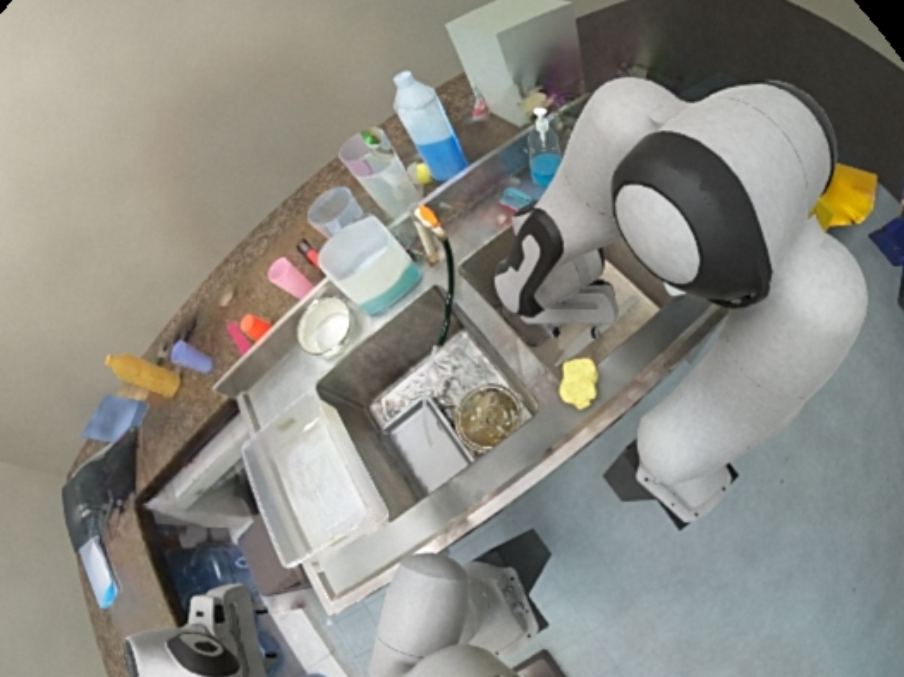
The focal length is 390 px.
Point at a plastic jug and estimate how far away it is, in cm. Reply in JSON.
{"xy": [346, 260], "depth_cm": 99.8}
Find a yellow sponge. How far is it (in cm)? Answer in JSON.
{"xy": [574, 387], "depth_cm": 78.6}
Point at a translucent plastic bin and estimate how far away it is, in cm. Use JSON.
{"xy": [335, 514], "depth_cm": 93.8}
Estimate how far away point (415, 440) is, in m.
1.23
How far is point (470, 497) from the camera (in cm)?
83.7
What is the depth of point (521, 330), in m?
1.22
